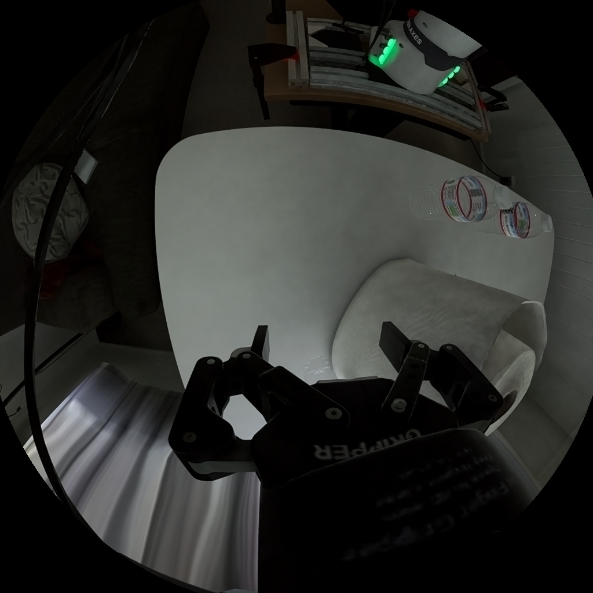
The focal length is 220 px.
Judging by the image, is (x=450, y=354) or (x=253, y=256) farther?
(x=253, y=256)

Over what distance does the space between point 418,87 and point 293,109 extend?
0.871 meters

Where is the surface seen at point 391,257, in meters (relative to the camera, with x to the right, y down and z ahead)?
(0.170, -0.070, 0.356)

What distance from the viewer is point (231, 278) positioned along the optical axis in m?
0.355

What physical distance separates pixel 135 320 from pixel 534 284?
2021mm

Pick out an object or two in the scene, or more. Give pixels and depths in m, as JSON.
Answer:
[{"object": "water bottle", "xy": [464, 201], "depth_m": 0.189}]

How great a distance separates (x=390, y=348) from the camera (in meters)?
0.137

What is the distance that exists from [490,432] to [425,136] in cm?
146.2

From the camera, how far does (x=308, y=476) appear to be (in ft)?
0.113

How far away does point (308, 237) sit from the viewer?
34.0cm

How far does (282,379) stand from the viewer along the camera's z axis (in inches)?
3.29

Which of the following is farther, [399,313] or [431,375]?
[399,313]

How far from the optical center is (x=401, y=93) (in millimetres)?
254

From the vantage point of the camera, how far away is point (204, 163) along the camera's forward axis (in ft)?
0.955

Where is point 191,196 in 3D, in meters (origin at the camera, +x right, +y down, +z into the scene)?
(-0.178, -0.170, 0.307)

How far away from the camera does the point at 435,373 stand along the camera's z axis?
104 mm

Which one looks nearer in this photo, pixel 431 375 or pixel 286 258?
pixel 431 375

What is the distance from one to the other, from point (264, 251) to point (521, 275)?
28.09 inches
